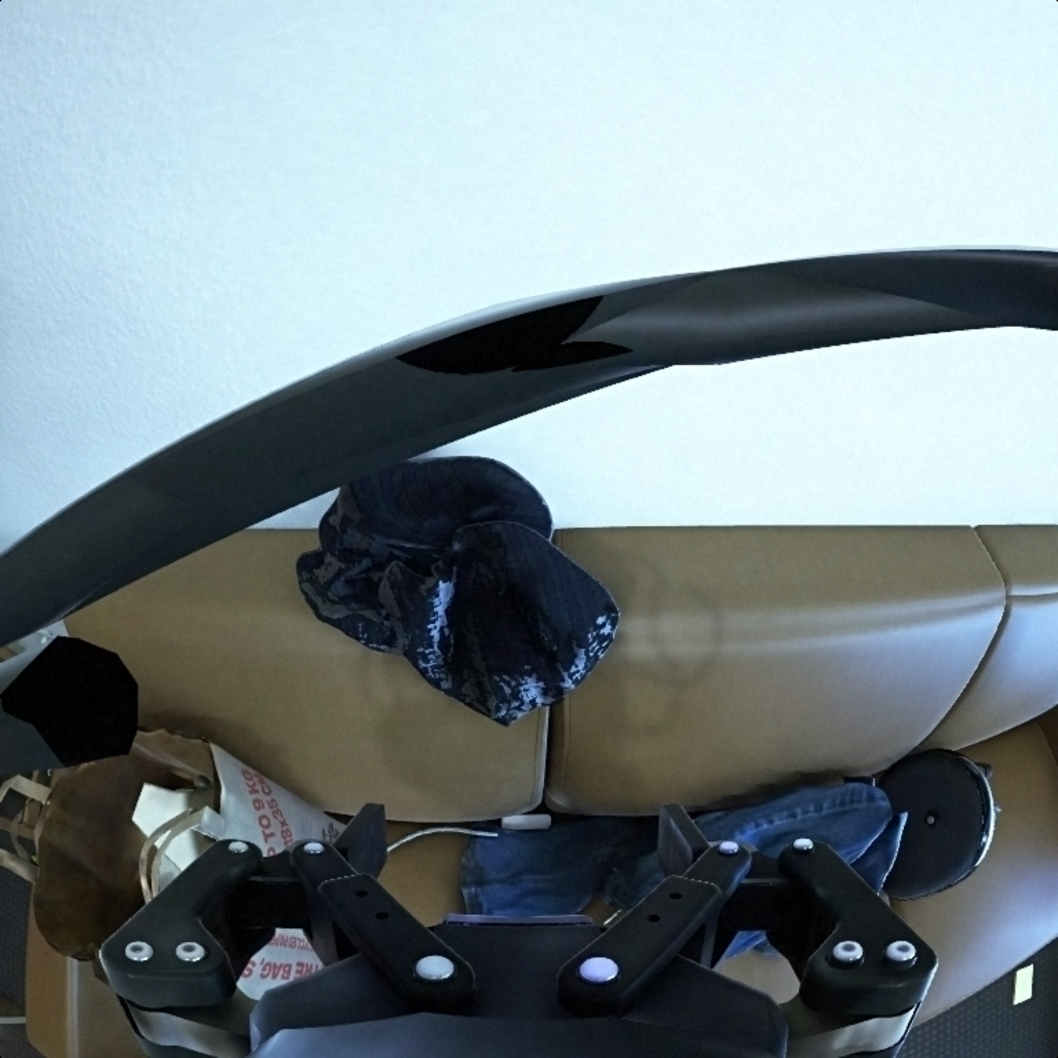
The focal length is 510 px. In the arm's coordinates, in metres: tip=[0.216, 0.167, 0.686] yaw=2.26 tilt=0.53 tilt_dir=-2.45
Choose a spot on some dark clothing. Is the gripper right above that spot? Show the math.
Dark clothing: at (511, 630)
Spot straight below the gripper: (526, 865)
Error right in the image ~ -0.011 m
Error up in the image ~ 0.155 m
Image right, in the arm's axes = (cos(yaw), sin(yaw)) = (cos(2.26), sin(2.26)) = (-0.636, 0.772)
Image up, in the arm's axes = (-sin(yaw), cos(yaw)) = (-0.772, -0.636)
Move = error right * image right + error up * image up = -0.011 * (-0.636, 0.772) + 0.155 * (-0.772, -0.636) = (-0.113, -0.107) m
Goal = tip + move = (0.216, 0.167) + (-0.113, -0.107) = (0.103, 0.060) m
Distance to move = sqrt((-0.113)**2 + (-0.107)**2) = 0.156 m
Lined up (within 0.02 m)? 0.156 >= 0.02, so no
